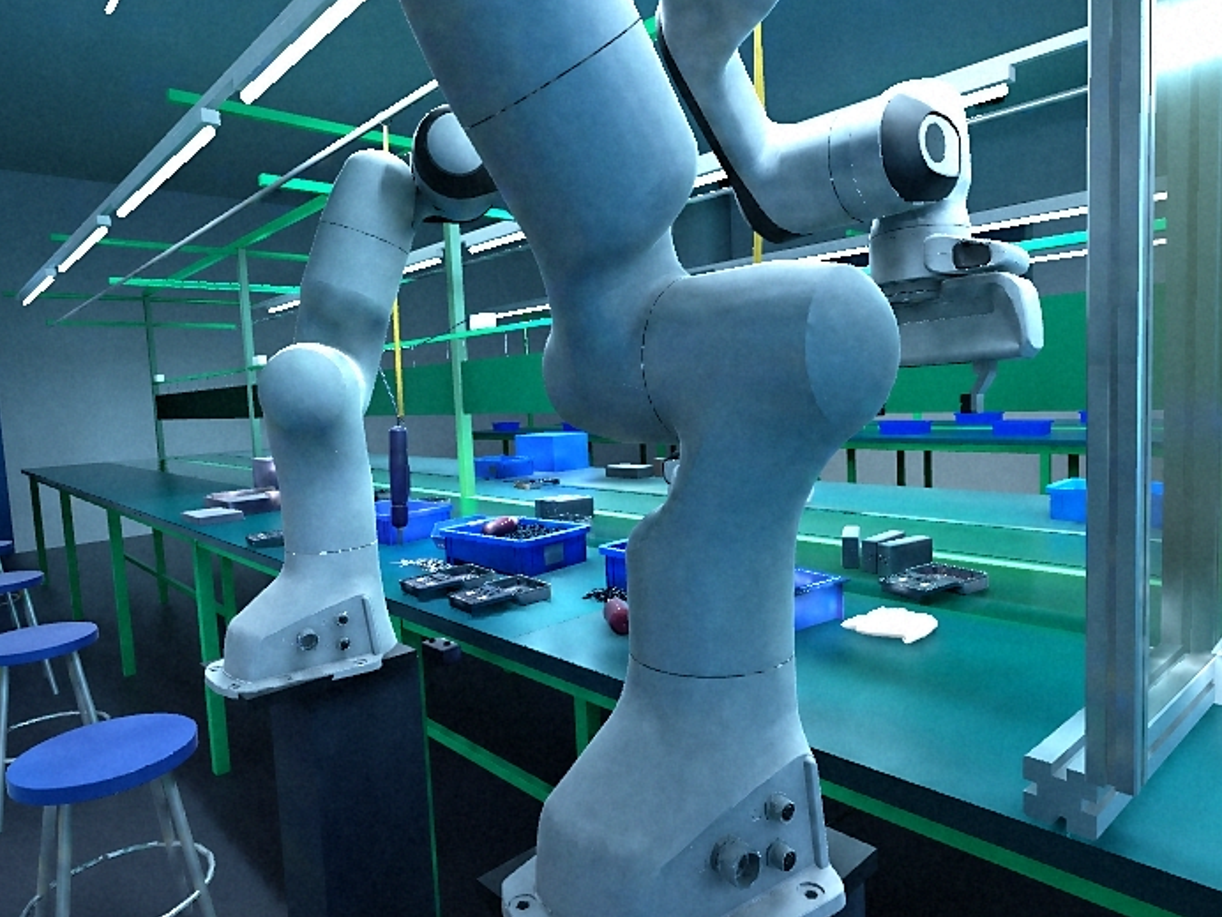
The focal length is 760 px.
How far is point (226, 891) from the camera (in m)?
1.726
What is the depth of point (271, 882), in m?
1.750
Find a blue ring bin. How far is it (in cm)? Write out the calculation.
Location: (562, 552)
Edges: (445, 547), (586, 547)
Size in pixels = 586 - 445 = 141 px
Physical size ≈ 27.5 cm
Distance = focal length · physical size / size in pixels = 760 · 27.5 / 141 = 148.2 cm
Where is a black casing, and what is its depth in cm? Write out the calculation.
Location: (919, 587)
Edges: (881, 586), (988, 574)
Size in pixels = √((988 - 881)² + (586 - 574)²) = 108 px
Physical size ≈ 15.8 cm
Distance = focal length · physical size / size in pixels = 760 · 15.8 / 108 = 111.2 cm
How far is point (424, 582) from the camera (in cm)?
127.4
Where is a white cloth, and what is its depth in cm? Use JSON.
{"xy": [915, 626], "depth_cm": 94.3}
